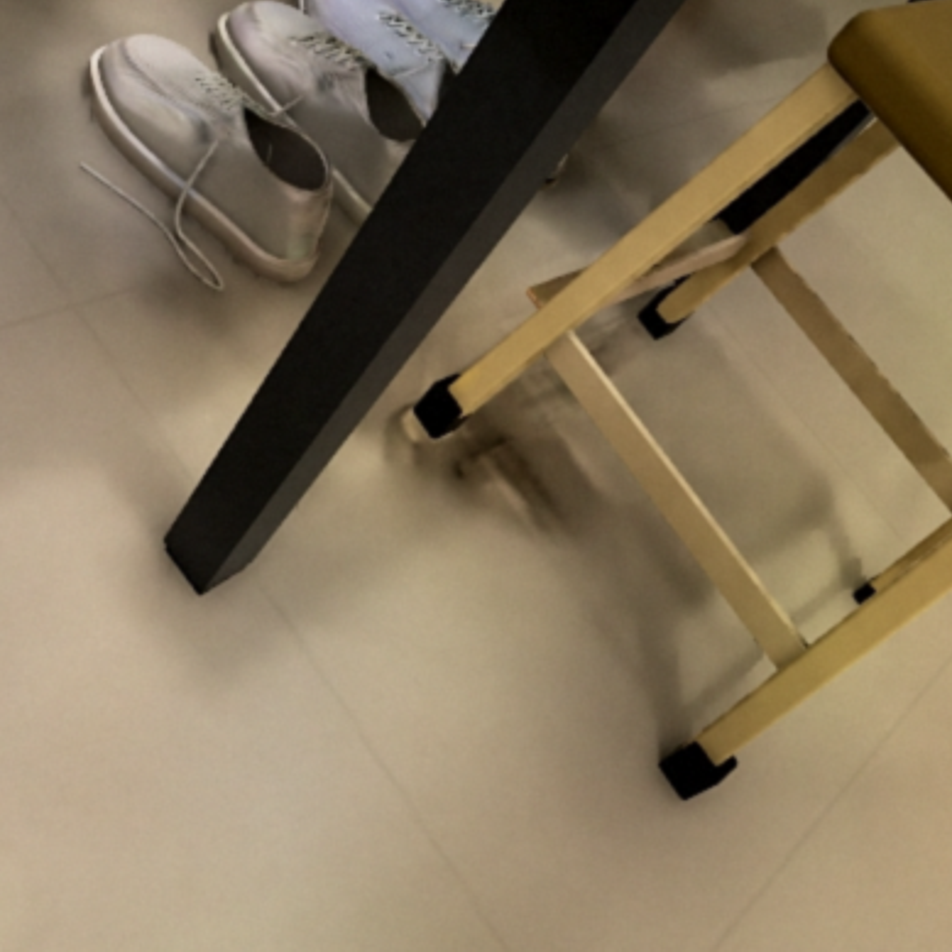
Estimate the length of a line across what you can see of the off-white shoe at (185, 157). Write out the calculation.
True size ≈ 22.3 cm
Opposite edges: (88, 86), (318, 254)
Apparent size = sqrt((318 - 88)^2 + (254 - 86)^2) = 285 px
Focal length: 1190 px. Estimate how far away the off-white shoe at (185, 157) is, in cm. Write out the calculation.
Depth = focal length * true size / apparent size = 1190 * 22.3 / 285 = 93.1 cm
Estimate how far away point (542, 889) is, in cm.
74.8
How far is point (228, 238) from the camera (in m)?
0.92
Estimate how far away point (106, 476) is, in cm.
76.7
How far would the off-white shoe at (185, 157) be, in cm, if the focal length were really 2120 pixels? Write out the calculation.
Depth = focal length * true size / apparent size = 2120 * 22.3 / 285 = 165.9 cm
